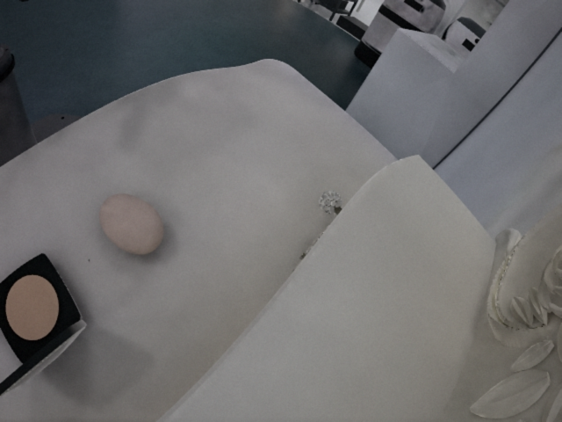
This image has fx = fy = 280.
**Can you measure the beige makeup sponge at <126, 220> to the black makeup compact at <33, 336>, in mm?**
118 mm

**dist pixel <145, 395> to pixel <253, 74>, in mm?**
427 mm

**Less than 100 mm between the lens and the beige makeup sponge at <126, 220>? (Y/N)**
N

